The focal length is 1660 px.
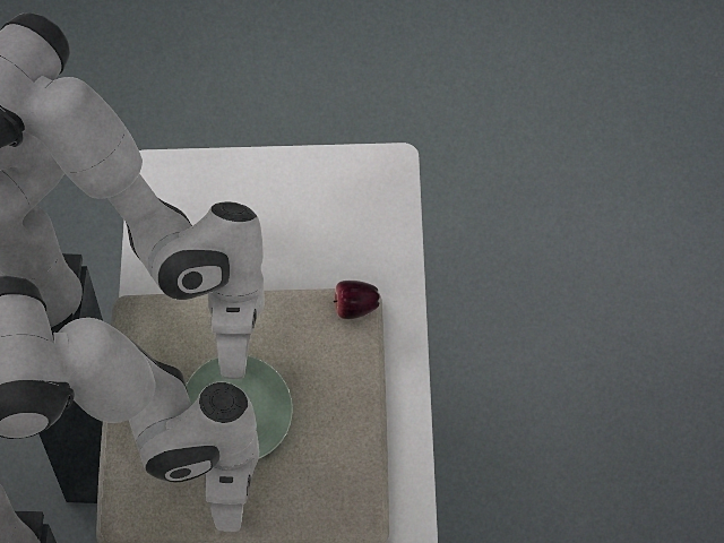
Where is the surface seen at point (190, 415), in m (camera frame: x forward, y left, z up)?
(2.420, 0.250, -0.210)

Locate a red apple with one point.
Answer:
[346, 294]

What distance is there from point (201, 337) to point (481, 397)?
977 mm

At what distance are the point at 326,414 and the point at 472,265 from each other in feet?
3.74

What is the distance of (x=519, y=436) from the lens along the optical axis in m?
3.58

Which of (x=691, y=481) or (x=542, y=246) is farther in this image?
(x=542, y=246)

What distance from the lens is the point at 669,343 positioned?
369.6 cm

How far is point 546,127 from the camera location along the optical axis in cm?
402.3

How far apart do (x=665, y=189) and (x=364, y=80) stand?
2.579 ft

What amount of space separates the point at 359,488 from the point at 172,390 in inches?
15.15

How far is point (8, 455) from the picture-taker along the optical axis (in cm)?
357.6

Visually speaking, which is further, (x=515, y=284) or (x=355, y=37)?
(x=355, y=37)

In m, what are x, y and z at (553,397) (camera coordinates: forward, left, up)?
(3.628, -0.419, -0.276)

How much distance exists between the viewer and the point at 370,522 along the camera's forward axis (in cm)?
264.6

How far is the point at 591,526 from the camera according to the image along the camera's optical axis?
346.5 centimetres

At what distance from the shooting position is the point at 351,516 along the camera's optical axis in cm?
265.0

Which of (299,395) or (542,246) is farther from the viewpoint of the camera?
(542,246)

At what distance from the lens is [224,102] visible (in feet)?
13.39
